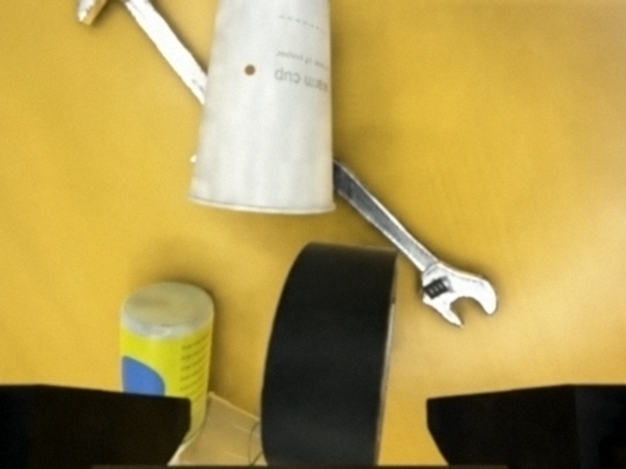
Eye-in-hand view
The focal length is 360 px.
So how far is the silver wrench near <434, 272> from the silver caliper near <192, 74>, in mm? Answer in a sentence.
In the real scene, the silver wrench near <434, 272> and the silver caliper near <192, 74> are separated by 206mm, point to point.
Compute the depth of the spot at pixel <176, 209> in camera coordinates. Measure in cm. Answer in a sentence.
The distance between the lens and the spot at pixel <176, 209> is 28.5cm.
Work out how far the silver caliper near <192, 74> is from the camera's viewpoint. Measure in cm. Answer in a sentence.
Relative to the camera, the silver caliper near <192, 74> sits at a depth of 24.3cm.
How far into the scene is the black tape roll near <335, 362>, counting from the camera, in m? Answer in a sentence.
The black tape roll near <335, 362> lies at roughly 0.146m from the camera.
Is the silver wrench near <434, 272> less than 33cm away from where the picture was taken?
Yes.
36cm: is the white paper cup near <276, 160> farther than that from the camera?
No.
